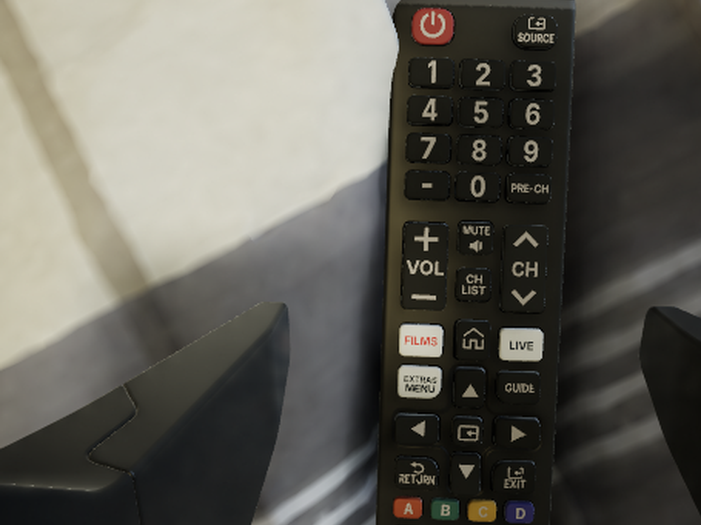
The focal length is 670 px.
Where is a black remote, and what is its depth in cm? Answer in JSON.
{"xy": [456, 80], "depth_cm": 15.4}
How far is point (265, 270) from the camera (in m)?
0.150
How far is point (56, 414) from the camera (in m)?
0.148
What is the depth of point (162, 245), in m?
0.147
